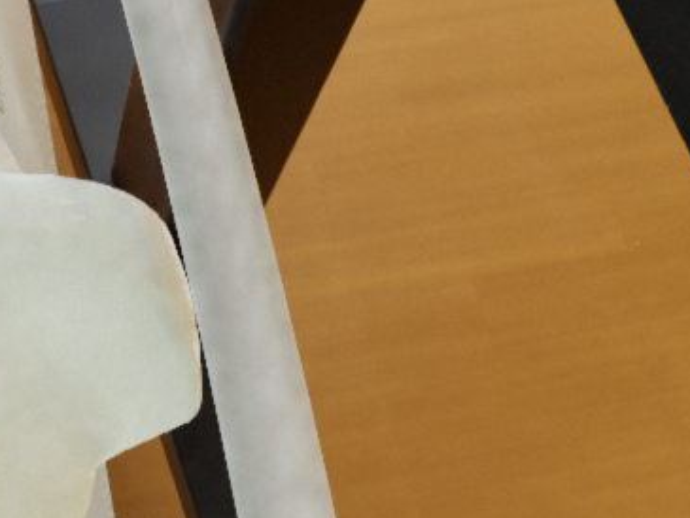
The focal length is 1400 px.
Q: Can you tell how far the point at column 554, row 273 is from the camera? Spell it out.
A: one thousand one hundred thirty-two millimetres
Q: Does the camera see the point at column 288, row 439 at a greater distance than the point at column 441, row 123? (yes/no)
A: no
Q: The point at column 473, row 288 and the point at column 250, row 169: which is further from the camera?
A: the point at column 473, row 288
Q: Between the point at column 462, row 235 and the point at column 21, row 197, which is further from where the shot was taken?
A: the point at column 462, row 235
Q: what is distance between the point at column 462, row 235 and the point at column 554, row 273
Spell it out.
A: seventy-seven millimetres
